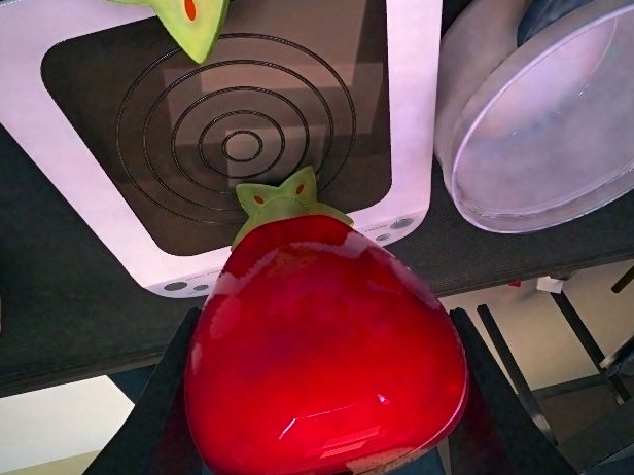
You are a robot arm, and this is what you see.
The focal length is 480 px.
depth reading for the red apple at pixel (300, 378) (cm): 7
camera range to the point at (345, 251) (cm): 9
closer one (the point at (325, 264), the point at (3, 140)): point at (325, 264)
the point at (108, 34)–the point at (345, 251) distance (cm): 11
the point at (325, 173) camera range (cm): 21
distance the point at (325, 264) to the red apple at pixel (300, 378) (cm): 2
